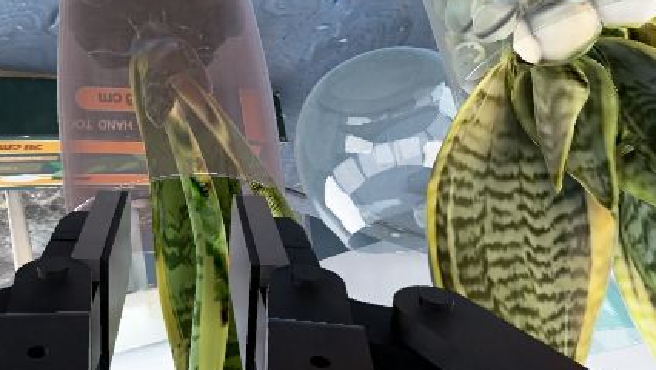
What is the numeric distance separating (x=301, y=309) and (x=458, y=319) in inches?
0.87

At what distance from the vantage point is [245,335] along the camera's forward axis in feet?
0.423

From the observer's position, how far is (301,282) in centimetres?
11.5

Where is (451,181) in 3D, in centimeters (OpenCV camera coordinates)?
(5.8, -0.3, 38.4)

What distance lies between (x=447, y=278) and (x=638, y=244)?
0.099m

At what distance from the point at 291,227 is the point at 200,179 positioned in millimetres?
185

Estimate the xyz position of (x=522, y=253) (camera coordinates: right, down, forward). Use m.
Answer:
(0.091, 0.032, 0.388)

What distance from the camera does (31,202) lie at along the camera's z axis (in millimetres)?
1458

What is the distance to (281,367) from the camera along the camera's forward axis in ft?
0.279

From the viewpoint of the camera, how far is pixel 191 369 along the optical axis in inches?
12.13

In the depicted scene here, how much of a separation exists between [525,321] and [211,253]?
0.158 metres

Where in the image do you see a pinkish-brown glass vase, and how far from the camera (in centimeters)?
(143,105), 30.1 centimeters

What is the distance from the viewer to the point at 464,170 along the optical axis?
0.386 meters

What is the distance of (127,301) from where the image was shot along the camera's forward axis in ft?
3.528

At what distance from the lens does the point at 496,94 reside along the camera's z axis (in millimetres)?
398
